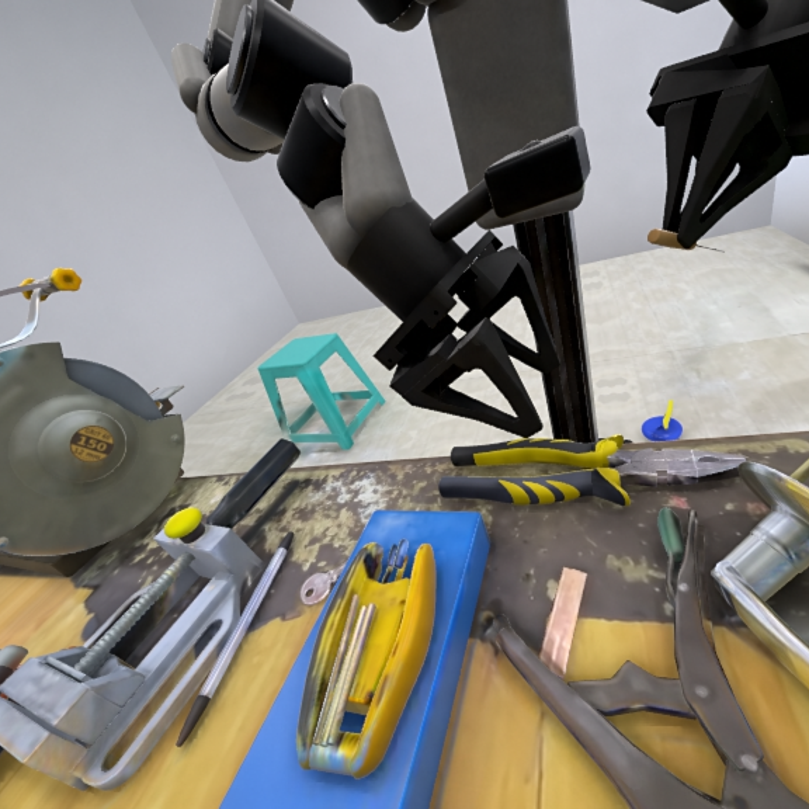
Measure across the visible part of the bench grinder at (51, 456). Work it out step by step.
Physical span ≈ 20.4 cm
Edges: (51, 342), (51, 574)
Span in pixels = 574 - 342 = 232 px
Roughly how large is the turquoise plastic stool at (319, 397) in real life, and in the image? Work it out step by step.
Physical span ≈ 58.1 cm
Edges: (282, 347), (353, 444)
Span in pixels = sqrt((353 - 282)^2 + (444 - 347)^2) = 120 px
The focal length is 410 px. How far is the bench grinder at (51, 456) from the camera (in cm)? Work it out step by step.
Distance = focal length * physical span / span in pixels = 410 * 20.4 / 232 = 36.1 cm
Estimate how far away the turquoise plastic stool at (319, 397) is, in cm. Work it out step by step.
Distance = focal length * physical span / span in pixels = 410 * 58.1 / 120 = 198.5 cm
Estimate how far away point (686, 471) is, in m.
0.255
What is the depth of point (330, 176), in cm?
23.3
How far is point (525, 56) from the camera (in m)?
0.509
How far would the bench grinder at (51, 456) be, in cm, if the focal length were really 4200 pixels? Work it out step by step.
Distance = focal length * physical span / span in pixels = 4200 * 20.4 / 232 = 369.3 cm
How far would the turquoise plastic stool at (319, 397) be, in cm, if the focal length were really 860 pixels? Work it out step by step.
Distance = focal length * physical span / span in pixels = 860 * 58.1 / 120 = 416.4 cm
